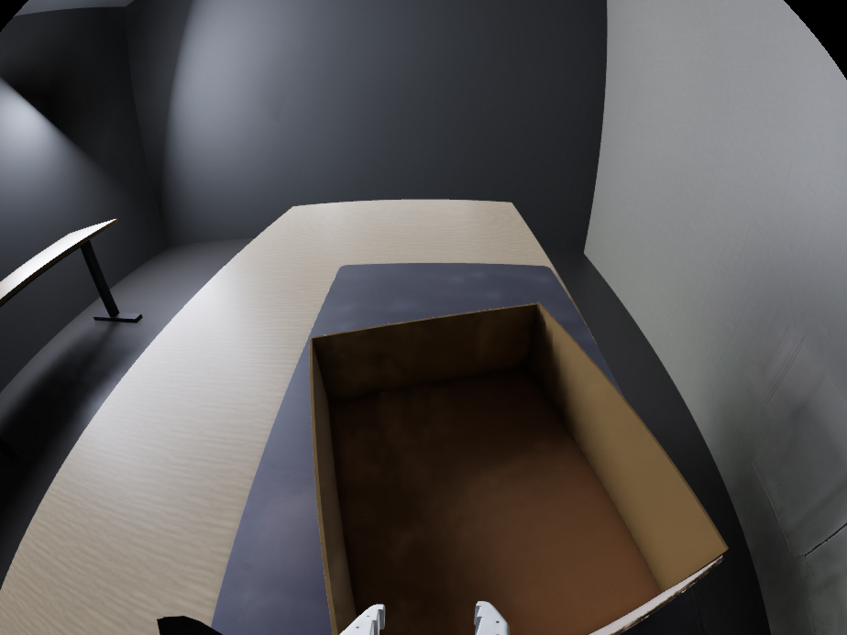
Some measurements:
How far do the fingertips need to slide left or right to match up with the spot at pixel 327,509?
left: 2.3 in
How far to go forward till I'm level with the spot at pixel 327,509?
approximately 3.2 in
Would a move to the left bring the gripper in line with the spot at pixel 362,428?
yes
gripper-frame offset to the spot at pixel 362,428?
left: 2.0 in, up: 2.4 in, forward: 8.4 in
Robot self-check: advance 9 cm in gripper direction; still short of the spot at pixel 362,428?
yes
